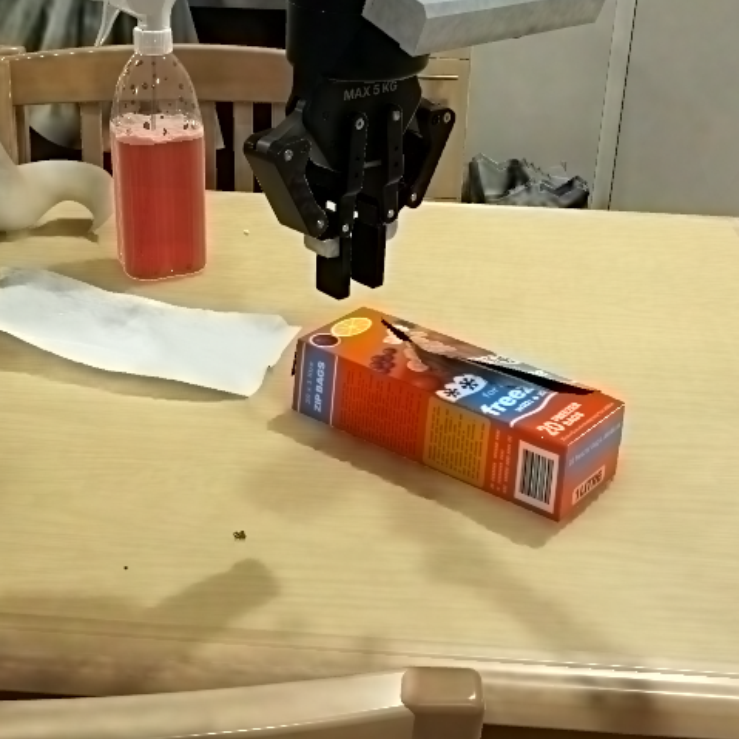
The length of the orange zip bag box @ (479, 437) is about 22.9 cm.
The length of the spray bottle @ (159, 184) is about 19.0 cm.
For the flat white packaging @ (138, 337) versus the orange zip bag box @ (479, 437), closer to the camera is the orange zip bag box.
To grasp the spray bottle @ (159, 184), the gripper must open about 8.1 cm.
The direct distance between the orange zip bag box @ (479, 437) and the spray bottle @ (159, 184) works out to 41.0 cm.
